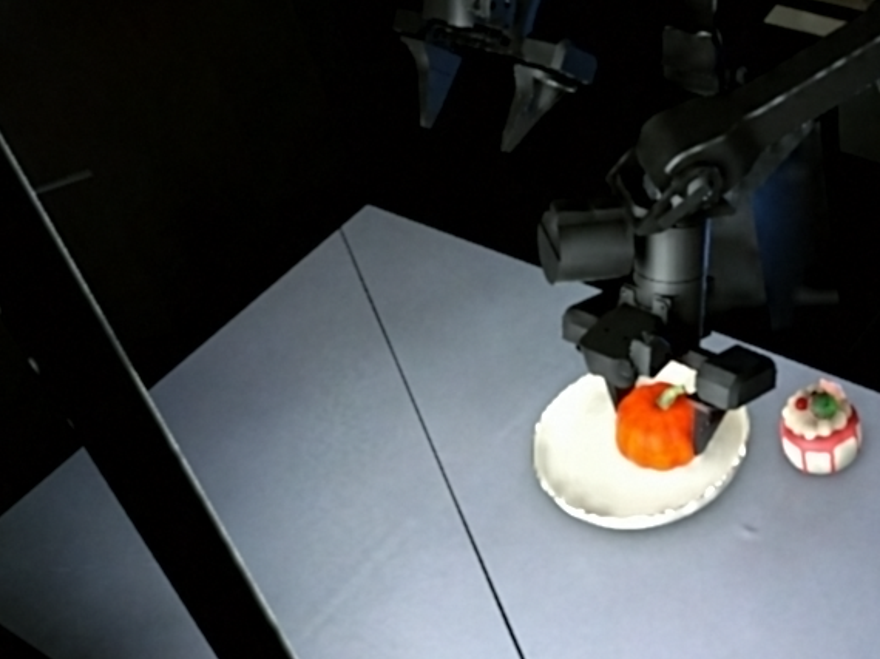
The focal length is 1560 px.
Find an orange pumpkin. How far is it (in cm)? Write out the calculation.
Location: (641, 434)
Endpoints: (651, 384), (656, 472)
Apparent span = √((656 - 651)² + (472 - 384)²) = 88 px
Physical span ≈ 7.6 cm
Depth = focal length × physical span / apparent span = 1560 × 7.6 / 88 = 134.7 cm
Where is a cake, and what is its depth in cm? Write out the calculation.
Location: (815, 412)
Endpoints: (799, 390), (839, 469)
Apparent span = √((839 - 799)² + (469 - 390)²) = 89 px
Physical span ≈ 7.5 cm
Depth = focal length × physical span / apparent span = 1560 × 7.5 / 89 = 131.5 cm
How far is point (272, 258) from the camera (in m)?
2.989
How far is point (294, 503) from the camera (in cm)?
145.8
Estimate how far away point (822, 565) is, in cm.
127.5
